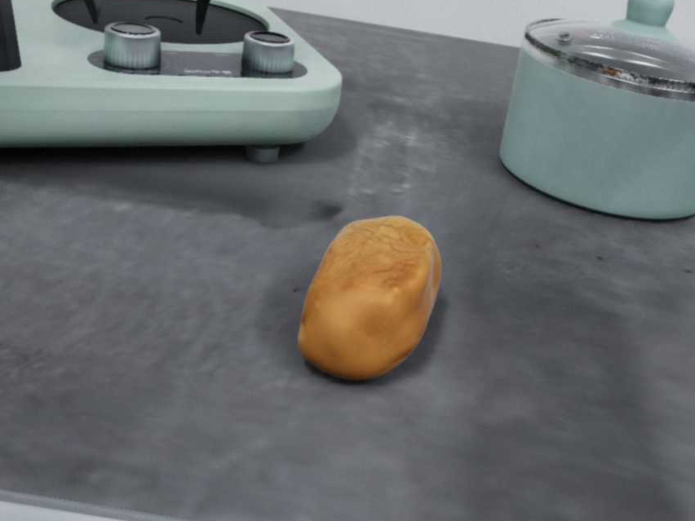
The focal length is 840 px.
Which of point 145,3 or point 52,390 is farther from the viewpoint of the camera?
point 145,3

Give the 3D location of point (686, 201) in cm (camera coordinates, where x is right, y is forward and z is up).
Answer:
(22.6, 55.2, 3.9)

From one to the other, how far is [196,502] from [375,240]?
0.435ft

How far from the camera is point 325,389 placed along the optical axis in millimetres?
348

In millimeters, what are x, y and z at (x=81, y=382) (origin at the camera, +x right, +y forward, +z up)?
(-103, 332, -48)

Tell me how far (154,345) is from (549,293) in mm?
210

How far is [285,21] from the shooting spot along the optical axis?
2.983 ft

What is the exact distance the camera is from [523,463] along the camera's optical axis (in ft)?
1.058

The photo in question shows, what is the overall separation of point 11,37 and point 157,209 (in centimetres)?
17.6

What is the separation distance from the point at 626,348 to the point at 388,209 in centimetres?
17.2

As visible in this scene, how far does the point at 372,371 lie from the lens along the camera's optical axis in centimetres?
34.4

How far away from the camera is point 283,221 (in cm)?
48.0

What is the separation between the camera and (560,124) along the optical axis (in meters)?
0.540

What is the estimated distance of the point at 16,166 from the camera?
49.6 cm

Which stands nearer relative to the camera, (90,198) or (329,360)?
(329,360)

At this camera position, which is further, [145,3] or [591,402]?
[145,3]

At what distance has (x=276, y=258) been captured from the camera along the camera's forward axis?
0.441m
